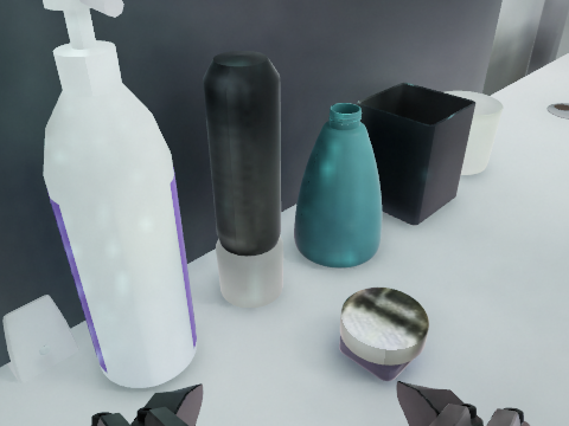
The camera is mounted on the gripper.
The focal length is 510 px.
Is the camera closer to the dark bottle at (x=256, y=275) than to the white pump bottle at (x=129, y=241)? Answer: no
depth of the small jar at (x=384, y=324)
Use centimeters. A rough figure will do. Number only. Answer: 35
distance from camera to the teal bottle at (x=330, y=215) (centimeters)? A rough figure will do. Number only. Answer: 43
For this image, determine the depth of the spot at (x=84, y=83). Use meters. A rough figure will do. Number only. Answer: 0.25
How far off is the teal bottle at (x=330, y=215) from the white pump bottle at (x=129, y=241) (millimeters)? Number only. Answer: 197
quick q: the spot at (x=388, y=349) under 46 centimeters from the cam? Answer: yes
